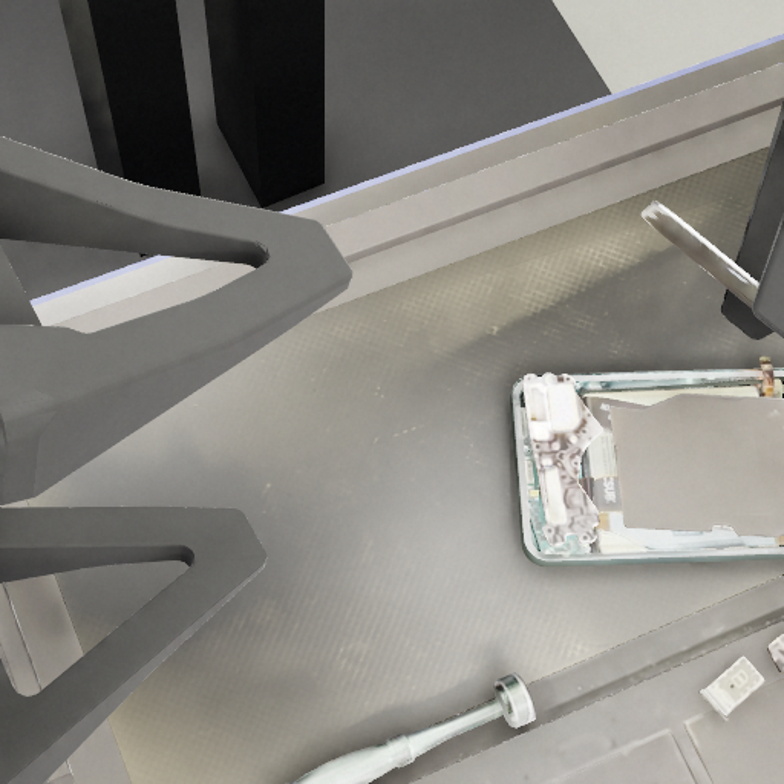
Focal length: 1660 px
the small white rectangular block at column 743, row 685 aperture needed (centimeters): 1
